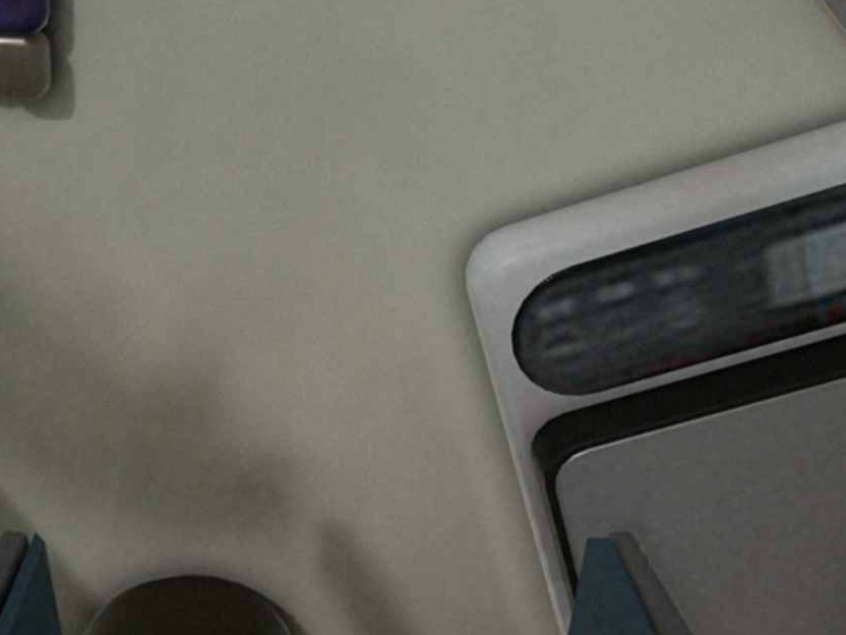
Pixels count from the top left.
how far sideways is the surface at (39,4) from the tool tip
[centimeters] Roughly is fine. 6 cm left
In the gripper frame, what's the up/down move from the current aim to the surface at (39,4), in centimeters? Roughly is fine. 7 cm up
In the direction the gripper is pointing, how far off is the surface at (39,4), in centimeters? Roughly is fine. 9 cm
